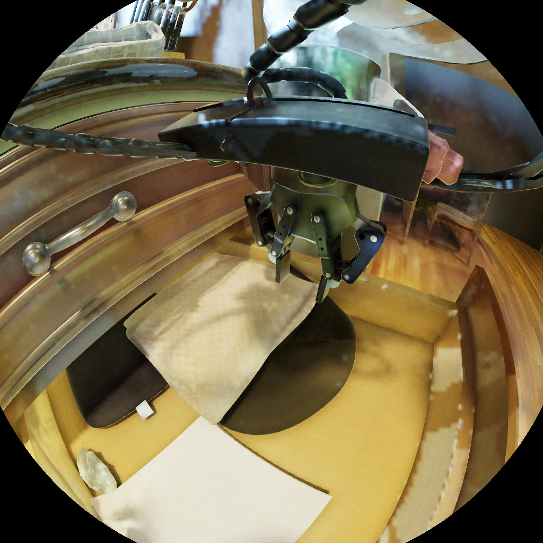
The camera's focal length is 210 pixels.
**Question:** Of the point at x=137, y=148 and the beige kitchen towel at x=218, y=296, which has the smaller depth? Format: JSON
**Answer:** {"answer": "point at x=137, y=148"}

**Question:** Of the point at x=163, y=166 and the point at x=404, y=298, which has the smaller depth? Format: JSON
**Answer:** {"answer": "point at x=163, y=166"}

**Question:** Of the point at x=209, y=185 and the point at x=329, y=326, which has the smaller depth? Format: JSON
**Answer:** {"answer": "point at x=209, y=185"}

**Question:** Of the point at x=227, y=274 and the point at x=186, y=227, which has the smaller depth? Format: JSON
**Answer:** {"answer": "point at x=186, y=227"}

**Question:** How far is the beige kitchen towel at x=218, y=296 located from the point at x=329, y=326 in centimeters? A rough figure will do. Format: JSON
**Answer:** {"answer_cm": 15}

